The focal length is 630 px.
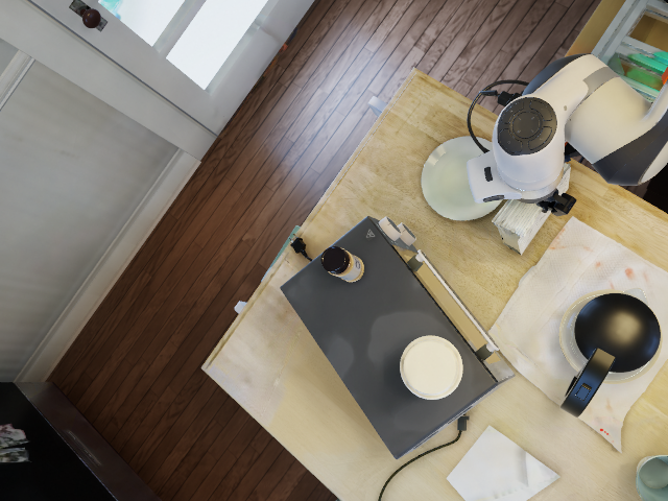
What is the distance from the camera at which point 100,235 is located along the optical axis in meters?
2.33

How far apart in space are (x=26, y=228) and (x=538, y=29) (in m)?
1.83

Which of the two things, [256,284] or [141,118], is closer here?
[141,118]

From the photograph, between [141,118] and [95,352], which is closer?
[141,118]

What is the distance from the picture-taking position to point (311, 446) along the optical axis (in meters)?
1.25

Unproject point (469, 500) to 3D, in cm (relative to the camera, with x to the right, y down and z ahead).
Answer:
(24.5, 45.3, 113.8)

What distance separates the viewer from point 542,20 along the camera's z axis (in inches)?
84.90

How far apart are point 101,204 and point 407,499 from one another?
1.57 meters

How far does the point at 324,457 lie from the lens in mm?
1240

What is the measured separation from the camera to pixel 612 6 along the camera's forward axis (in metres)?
1.28

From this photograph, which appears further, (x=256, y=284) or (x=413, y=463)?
(x=256, y=284)

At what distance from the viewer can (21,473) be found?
1.91 meters

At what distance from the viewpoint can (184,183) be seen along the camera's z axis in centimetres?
248.8

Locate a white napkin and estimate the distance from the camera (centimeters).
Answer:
(484, 476), 113.0 centimeters

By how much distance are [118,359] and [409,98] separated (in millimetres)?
1678

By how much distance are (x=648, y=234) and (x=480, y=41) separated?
1.30 metres

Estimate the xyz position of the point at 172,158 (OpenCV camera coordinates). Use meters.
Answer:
(-0.612, -0.351, 2.386)

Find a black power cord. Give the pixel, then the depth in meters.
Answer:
[460,427], 1.155 meters

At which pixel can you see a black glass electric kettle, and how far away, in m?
(590,333), 0.927 m

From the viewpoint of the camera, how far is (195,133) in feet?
7.79
